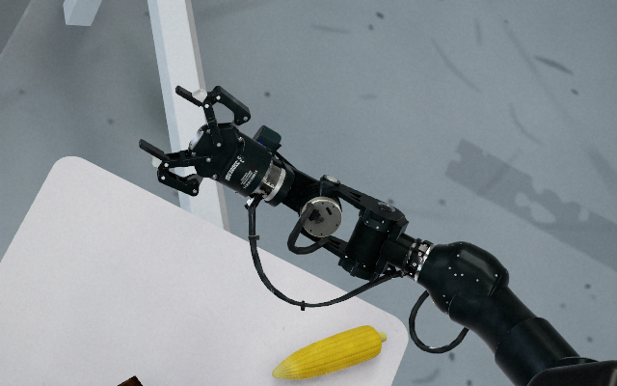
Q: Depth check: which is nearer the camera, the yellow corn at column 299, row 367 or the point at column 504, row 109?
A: The yellow corn at column 299, row 367.
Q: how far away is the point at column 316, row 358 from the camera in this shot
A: 3.39 meters.
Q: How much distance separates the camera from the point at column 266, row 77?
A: 4.65 meters.
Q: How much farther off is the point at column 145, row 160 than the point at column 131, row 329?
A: 1.08 meters.
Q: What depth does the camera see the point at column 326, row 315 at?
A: 3.49 meters.
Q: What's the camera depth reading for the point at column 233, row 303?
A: 3.45 meters.
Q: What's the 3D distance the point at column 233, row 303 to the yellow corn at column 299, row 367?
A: 0.15 meters.
